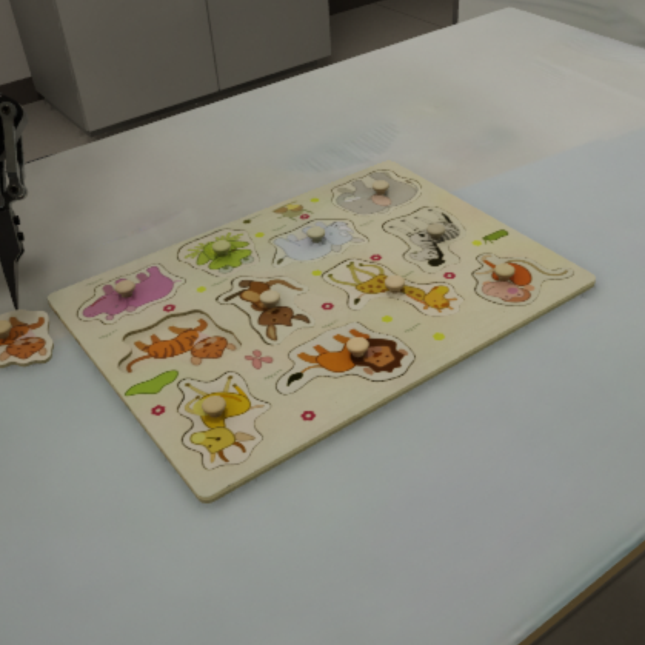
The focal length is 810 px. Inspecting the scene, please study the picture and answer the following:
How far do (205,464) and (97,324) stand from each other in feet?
0.480

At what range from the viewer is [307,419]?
429mm

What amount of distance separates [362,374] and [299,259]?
0.415 ft

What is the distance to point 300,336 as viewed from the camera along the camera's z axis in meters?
0.485

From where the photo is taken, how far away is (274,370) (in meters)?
0.462

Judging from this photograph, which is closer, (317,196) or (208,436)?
(208,436)

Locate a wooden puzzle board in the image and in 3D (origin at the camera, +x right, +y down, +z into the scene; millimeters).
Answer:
(188, 342), at (-81, 12, 491)

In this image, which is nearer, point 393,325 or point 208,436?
point 208,436

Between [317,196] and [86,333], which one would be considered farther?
[317,196]

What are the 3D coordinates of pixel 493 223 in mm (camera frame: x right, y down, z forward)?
(121, -70, 572)

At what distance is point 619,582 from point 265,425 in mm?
942

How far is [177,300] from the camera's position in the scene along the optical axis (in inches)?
20.52

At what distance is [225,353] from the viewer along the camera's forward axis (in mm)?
481

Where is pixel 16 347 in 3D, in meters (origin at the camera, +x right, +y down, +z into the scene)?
(-0.188, 0.015, 0.497)

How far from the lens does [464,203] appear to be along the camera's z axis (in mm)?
596

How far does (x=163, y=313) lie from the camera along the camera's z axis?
1.678ft

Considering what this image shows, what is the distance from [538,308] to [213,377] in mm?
201

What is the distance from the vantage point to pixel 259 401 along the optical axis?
442mm
